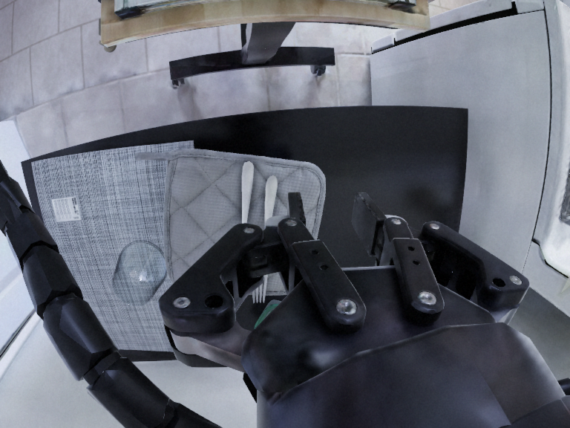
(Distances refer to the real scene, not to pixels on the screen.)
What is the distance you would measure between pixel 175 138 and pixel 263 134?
0.142 m

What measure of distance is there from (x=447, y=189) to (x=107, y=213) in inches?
26.39

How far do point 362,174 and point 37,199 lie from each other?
0.621 metres

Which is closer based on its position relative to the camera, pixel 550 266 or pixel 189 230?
pixel 189 230

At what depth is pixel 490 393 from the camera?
29 millimetres

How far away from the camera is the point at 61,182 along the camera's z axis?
1.357 feet

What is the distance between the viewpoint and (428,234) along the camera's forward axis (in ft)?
0.400

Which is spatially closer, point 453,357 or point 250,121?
point 453,357

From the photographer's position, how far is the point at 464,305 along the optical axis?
0.081 m

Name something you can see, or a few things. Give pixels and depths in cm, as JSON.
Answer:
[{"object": "silver fork", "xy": [269, 182], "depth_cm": 35.7}, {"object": "silver spoon", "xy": [246, 195], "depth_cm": 35.2}, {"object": "clear stemless glass", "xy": [140, 264], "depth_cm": 39.7}]

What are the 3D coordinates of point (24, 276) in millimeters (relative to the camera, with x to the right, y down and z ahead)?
(-55, 13, 43)

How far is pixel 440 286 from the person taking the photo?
0.299ft

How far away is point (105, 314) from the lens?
51.6 centimetres

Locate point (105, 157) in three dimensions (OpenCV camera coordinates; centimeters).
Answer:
(-30.2, -9.5, 41.7)

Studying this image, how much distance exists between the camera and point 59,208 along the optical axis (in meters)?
0.427

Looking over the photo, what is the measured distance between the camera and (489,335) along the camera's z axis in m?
0.040

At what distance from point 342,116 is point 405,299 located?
0.434 meters

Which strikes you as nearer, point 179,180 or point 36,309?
point 36,309
